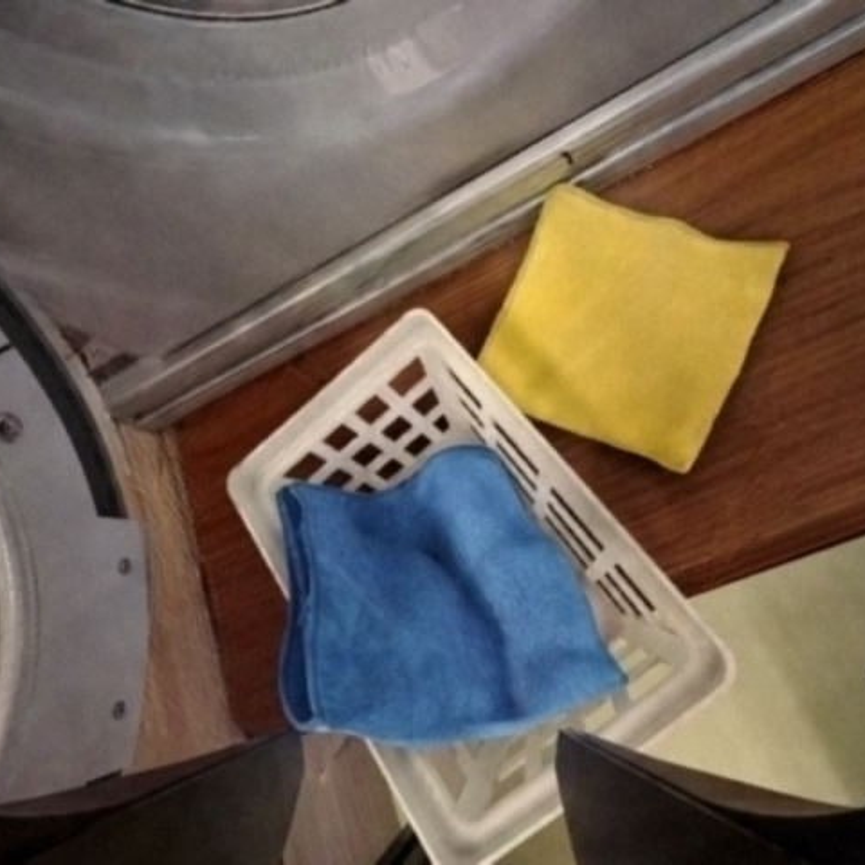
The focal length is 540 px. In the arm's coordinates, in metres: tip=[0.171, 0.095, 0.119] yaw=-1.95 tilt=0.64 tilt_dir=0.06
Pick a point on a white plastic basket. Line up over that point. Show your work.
White plastic basket: at (649, 714)
Going straight down, the gripper lands at: (498, 676)
Gap right in the image ~ 0.046 m
Gap up in the image ~ -0.004 m
Image right, in the arm's axes = (cos(yaw), sin(yaw)) = (cos(-1.95), sin(-1.95)) = (-0.370, -0.929)
Image up, in the arm's axes = (-sin(yaw), cos(yaw)) = (0.929, -0.370)
Move = gap right * image right + gap up * image up = 0.046 * (-0.370, -0.929) + (-0.004) * (0.929, -0.370) = (-0.021, -0.041) m
New position = tip + move = (0.171, 0.095) + (-0.021, -0.041) = (0.150, 0.054) m
Distance to move = sqrt((-0.021)**2 + (-0.041)**2) = 0.046 m
Lined up before moving (within 0.02 m)? 0.046 >= 0.02, so no
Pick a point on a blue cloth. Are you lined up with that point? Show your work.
Blue cloth: at (451, 595)
Going straight down, the gripper lands at: (498, 676)
Gap right in the image ~ -0.015 m
Gap up in the image ~ 0.025 m
Image right, in the arm's axes = (cos(yaw), sin(yaw)) = (cos(-1.95), sin(-1.95)) = (-0.370, -0.929)
Image up, in the arm's axes = (-sin(yaw), cos(yaw)) = (0.929, -0.370)
Move = gap right * image right + gap up * image up = -0.015 * (-0.370, -0.929) + 0.025 * (0.929, -0.370) = (0.029, 0.005) m
New position = tip + move = (0.171, 0.095) + (0.029, 0.005) = (0.200, 0.100) m
Distance to move = sqrt(0.029**2 + 0.005**2) = 0.029 m
Lined up (within 0.02 m)? 0.029 >= 0.02, so no
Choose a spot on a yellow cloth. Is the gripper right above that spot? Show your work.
Yellow cloth: at (626, 303)
Going straight down, the gripper lands at: (498, 676)
Gap right in the image ~ 0.051 m
Gap up in the image ~ 0.141 m
Image right, in the arm's axes = (cos(yaw), sin(yaw)) = (cos(-1.95), sin(-1.95)) = (-0.370, -0.929)
Image up, in the arm's axes = (-sin(yaw), cos(yaw)) = (0.929, -0.370)
Move = gap right * image right + gap up * image up = 0.051 * (-0.370, -0.929) + 0.141 * (0.929, -0.370) = (0.112, -0.100) m
New position = tip + move = (0.171, 0.095) + (0.112, -0.100) = (0.283, -0.005) m
Distance to move = sqrt(0.112**2 + (-0.100)**2) = 0.150 m
Lined up (within 0.02 m)? 0.150 >= 0.02, so no
